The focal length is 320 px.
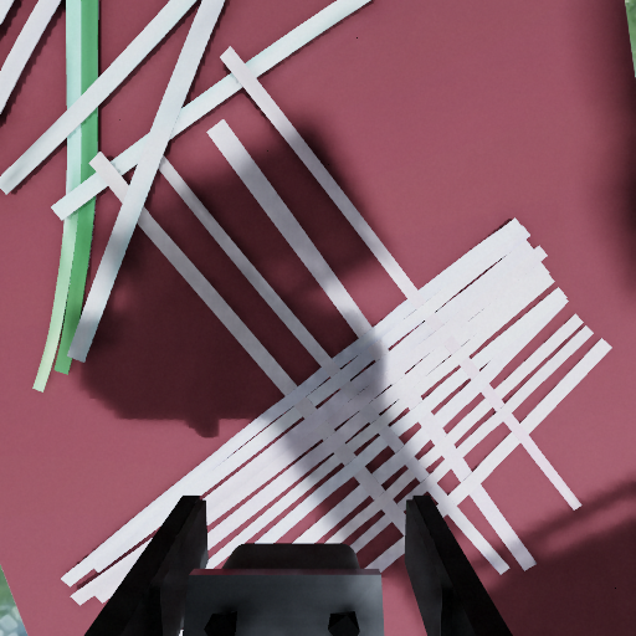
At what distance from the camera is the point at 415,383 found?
191 mm

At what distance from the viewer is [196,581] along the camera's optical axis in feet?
0.14

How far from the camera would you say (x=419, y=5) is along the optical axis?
0.565ft

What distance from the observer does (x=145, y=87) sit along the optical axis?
17.5cm

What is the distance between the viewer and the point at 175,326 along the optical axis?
7.43 inches

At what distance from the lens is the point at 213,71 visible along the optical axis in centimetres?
17.4

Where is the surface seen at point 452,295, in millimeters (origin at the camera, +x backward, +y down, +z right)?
(-187, -14, 79)

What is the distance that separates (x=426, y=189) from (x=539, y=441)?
17.0 centimetres

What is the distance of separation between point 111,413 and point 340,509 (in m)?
0.15

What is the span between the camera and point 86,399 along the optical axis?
0.632 feet

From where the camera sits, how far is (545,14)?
173mm

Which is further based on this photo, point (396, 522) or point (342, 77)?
point (396, 522)

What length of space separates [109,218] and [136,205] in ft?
0.08

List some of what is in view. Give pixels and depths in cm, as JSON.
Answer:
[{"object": "white strip", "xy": [16, 56], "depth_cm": 16.7}]

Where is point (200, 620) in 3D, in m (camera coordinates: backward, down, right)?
(-0.043, 0.041, -0.016)

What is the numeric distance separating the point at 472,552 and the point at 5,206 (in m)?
0.35

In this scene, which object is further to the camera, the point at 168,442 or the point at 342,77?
the point at 168,442
